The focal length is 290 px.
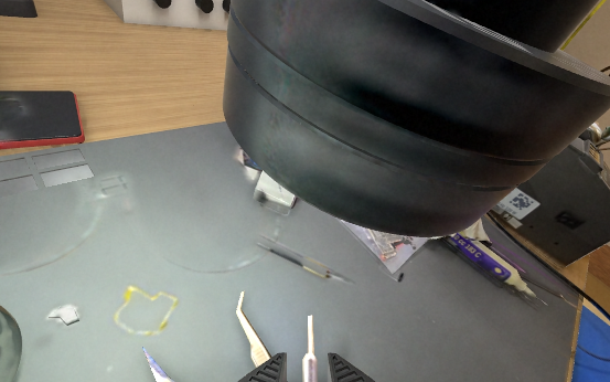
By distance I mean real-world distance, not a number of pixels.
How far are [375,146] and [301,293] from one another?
188 millimetres

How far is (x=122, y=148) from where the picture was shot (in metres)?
0.256

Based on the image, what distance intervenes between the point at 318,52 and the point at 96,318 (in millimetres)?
192

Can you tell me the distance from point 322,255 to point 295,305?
5.2 centimetres

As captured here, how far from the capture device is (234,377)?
0.160 metres

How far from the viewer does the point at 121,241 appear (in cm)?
19.6

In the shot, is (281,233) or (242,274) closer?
(242,274)

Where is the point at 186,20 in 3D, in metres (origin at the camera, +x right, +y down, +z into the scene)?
(-0.199, -0.287, 0.493)

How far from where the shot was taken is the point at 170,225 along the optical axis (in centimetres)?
21.6

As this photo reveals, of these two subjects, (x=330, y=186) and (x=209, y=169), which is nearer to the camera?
(x=330, y=186)

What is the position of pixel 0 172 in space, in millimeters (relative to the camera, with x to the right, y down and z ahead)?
(-215, -13, 206)

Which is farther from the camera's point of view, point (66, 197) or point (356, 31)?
point (66, 197)

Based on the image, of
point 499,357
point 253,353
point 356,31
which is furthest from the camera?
point 499,357

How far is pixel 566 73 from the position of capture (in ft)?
0.107

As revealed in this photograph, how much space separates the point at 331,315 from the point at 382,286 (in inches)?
2.20

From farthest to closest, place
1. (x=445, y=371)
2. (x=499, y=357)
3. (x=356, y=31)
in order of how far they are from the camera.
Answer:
1. (x=499, y=357)
2. (x=445, y=371)
3. (x=356, y=31)

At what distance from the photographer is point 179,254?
0.202 metres

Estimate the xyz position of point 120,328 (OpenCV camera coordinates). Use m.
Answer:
(-0.103, 0.077, 0.160)

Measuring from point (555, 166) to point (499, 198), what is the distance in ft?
1.158

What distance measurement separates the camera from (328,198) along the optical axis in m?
0.049

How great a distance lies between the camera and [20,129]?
0.754 feet

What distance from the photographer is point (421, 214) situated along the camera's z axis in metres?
0.049
